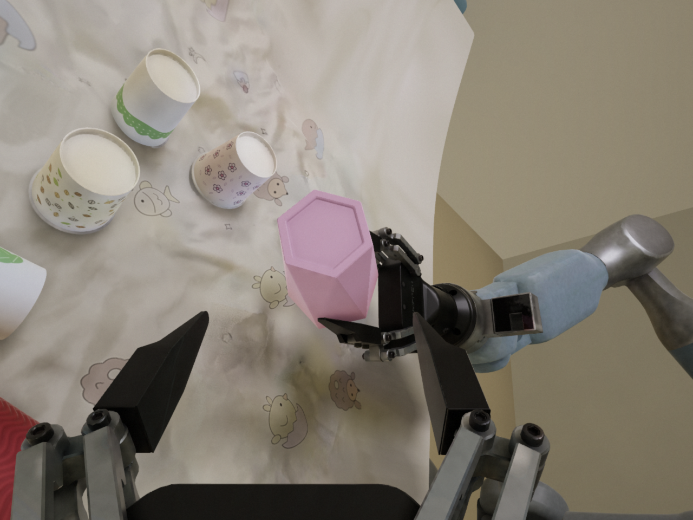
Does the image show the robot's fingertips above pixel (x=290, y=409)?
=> yep
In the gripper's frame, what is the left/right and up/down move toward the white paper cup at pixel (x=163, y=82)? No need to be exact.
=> 15 centimeters left and 9 centimeters up
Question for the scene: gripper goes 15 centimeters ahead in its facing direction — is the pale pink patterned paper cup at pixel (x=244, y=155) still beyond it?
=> yep
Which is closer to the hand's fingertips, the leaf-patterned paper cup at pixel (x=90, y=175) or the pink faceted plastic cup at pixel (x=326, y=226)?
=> the pink faceted plastic cup
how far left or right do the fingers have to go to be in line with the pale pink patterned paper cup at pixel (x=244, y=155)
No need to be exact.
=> 9 centimeters left
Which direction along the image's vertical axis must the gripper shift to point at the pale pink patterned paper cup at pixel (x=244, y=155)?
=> up
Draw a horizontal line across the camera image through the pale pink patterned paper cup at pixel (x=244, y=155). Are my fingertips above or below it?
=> below
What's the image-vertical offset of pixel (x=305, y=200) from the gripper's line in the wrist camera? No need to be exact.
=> 3 centimeters up
